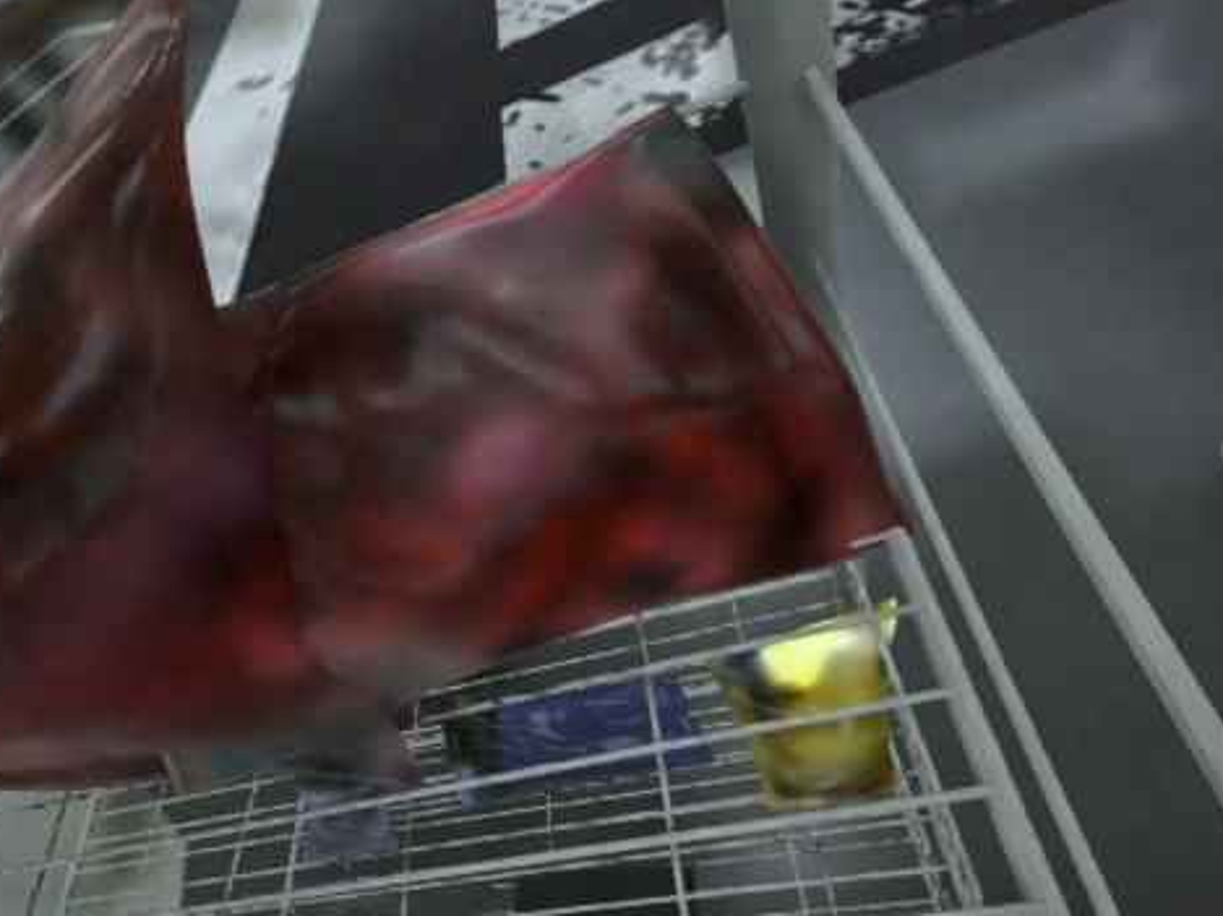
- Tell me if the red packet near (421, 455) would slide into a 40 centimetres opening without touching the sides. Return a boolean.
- true
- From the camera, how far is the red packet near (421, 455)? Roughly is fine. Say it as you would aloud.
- sixteen centimetres
